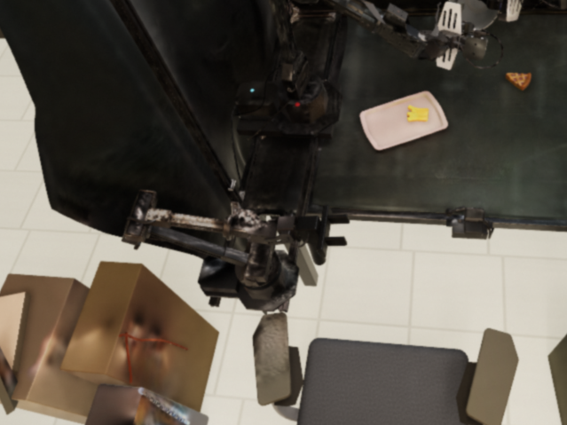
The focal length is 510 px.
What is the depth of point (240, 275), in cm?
110.8
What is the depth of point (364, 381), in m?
1.414
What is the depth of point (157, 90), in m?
1.013
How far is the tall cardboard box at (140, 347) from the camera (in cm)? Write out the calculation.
Real size ≈ 30.1 cm
Opposite edges: (131, 385), (159, 279)
Size in pixels = √((159 - 131)² + (385 - 279)²) = 110 px
Distance = focal length × real size / size in pixels = 510 × 30.1 / 110 = 139.6 cm
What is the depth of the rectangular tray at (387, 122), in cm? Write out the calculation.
Real size ≈ 22.4 cm
Opposite edges: (365, 133), (440, 107)
Size in pixels = √((440 - 365)² + (133 - 107)²) = 79 px
Distance = focal length × real size / size in pixels = 510 × 22.4 / 79 = 144.6 cm
